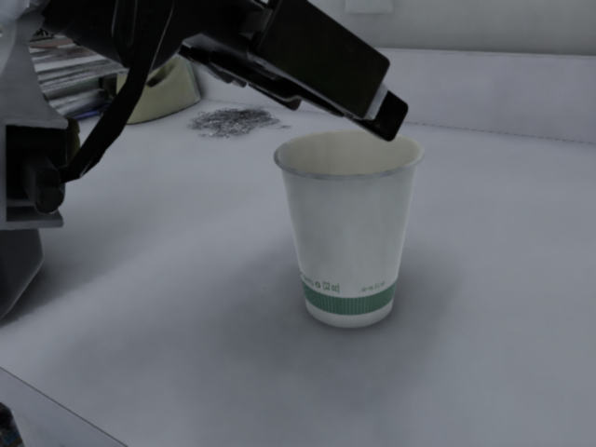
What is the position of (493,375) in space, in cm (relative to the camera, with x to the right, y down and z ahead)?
(10.7, 8.4, 28.5)

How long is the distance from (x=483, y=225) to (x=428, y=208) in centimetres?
5.6

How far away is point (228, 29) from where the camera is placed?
0.696ft

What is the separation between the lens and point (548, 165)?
569 mm

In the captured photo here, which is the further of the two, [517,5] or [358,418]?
[517,5]

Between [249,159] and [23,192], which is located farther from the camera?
[249,159]

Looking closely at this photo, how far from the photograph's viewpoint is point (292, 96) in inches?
9.35

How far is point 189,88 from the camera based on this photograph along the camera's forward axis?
0.89m

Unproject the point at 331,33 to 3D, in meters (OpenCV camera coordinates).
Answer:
(0.013, -0.073, 0.200)

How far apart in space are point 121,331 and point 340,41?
0.769 ft

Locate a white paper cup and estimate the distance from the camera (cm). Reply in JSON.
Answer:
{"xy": [344, 209], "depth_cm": 28.2}

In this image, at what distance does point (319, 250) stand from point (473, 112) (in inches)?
18.72

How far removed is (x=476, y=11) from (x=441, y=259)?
415mm

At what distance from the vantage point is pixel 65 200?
540mm

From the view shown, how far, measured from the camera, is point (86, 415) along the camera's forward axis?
27.2cm

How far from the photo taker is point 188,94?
89.0cm

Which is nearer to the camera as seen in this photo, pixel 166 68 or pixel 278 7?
pixel 278 7

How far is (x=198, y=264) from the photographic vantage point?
40.8cm
